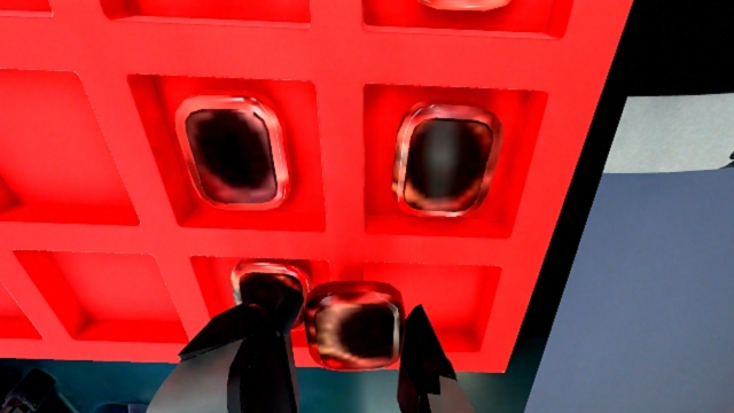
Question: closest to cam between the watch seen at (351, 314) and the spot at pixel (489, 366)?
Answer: the watch seen at (351, 314)

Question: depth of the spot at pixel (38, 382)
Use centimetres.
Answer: about 20.8cm

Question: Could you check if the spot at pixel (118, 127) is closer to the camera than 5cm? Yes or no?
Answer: no

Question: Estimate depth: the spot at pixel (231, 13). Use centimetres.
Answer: about 10.1cm

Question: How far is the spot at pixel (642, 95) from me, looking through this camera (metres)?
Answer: about 0.496m

